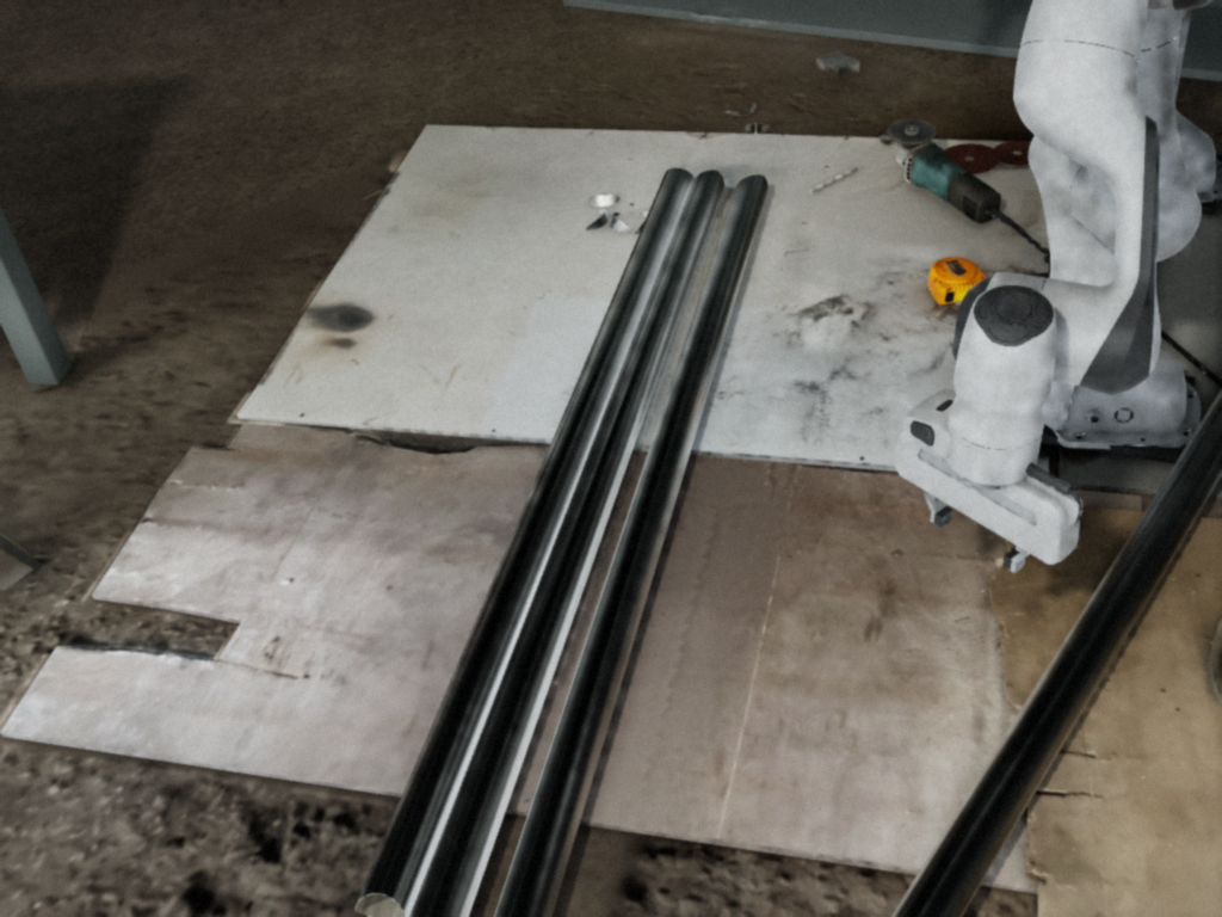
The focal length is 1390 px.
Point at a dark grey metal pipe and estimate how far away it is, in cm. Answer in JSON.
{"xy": [970, 832], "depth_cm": 132.2}
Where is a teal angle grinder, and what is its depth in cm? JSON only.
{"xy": [931, 158], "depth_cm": 228.5}
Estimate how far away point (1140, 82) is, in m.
1.503
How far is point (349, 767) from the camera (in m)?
1.534
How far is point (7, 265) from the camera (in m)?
2.016
